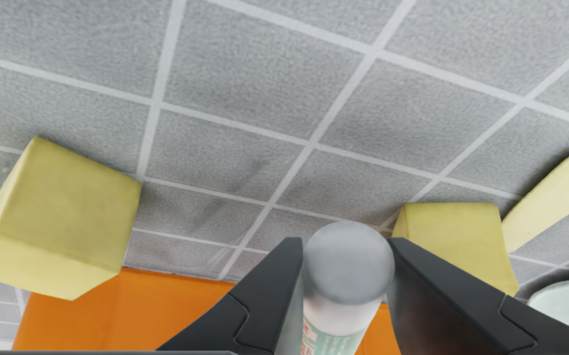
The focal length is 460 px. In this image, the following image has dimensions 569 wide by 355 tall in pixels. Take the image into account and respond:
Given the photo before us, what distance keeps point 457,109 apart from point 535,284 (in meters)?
0.15

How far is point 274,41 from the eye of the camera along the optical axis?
0.11m

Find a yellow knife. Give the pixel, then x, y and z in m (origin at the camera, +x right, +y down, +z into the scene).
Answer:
[556, 200], at (0.094, 0.008, 0.160)

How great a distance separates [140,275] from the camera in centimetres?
21.7

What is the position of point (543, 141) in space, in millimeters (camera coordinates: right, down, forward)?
(80, -11, 143)

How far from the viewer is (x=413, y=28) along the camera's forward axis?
0.11 metres

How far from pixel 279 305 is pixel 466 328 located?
0.090 feet

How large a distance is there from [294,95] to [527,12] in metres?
0.06

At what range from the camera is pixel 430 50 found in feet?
0.38

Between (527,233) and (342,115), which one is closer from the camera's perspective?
(342,115)

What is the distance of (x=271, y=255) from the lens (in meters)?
0.09

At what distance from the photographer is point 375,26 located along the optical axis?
0.11m

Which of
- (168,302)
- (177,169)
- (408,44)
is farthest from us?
(168,302)

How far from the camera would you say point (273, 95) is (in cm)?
12.8

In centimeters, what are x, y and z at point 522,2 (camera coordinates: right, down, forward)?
(5.3, -3.9, 10.4)

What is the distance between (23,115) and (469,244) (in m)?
0.15

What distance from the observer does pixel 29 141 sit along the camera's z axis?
0.15m
